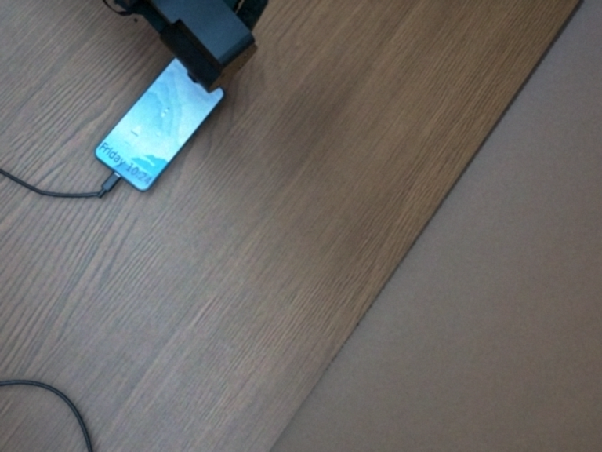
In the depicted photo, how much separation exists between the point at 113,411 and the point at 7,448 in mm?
112

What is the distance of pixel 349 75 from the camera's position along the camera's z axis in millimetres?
866

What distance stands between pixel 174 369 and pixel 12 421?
176mm

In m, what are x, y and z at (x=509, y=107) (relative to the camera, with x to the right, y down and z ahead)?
(0.278, -0.157, 0.912)

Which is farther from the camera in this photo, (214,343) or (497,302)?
(214,343)

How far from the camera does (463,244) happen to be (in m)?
0.684

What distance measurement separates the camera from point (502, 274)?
1.790 ft

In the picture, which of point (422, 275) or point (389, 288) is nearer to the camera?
point (422, 275)

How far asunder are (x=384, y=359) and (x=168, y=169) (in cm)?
33.8

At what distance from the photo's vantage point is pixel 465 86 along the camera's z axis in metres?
0.897

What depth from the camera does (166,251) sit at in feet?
2.581

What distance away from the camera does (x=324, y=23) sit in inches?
34.22

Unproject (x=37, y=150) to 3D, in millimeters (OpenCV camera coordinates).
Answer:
(-297, -85, 774)

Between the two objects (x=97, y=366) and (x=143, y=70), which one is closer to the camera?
(x=97, y=366)

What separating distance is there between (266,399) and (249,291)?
12.4cm

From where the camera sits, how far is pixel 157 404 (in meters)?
0.760

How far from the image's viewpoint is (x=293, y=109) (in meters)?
0.844
